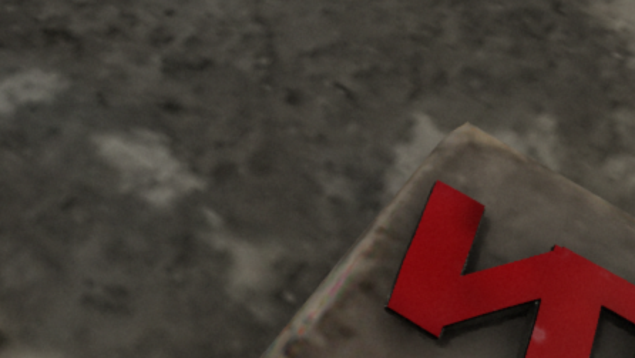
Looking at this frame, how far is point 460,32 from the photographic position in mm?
270

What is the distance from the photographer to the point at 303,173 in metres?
0.223

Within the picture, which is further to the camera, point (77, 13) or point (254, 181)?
point (77, 13)

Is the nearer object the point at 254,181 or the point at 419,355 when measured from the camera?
the point at 419,355

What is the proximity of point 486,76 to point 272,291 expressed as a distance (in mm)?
118

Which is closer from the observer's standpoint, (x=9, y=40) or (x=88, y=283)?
(x=88, y=283)

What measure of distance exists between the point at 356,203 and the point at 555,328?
0.084m

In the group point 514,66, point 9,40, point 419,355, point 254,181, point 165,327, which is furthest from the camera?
point 514,66

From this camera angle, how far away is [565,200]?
0.178 meters

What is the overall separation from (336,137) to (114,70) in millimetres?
81

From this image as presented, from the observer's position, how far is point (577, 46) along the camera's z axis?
0.273m

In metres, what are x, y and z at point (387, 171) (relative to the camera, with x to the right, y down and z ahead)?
(0.023, -0.002, 0.227)

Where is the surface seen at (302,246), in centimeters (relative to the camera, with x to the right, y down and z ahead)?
(-0.5, 2.0, 20.7)

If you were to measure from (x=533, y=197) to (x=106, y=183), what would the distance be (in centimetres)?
12.5

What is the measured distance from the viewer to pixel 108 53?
243 millimetres

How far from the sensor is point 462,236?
159mm

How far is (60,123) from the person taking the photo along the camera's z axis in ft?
0.732

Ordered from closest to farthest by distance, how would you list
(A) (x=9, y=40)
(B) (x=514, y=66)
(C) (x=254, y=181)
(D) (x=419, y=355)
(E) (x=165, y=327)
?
(D) (x=419, y=355)
(E) (x=165, y=327)
(C) (x=254, y=181)
(A) (x=9, y=40)
(B) (x=514, y=66)

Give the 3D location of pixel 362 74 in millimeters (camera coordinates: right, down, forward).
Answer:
(16, -37, 251)

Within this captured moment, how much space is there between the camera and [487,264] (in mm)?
164

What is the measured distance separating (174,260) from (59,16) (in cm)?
11.0

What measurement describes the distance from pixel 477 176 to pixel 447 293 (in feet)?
0.131

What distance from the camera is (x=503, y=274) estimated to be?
15.5 cm
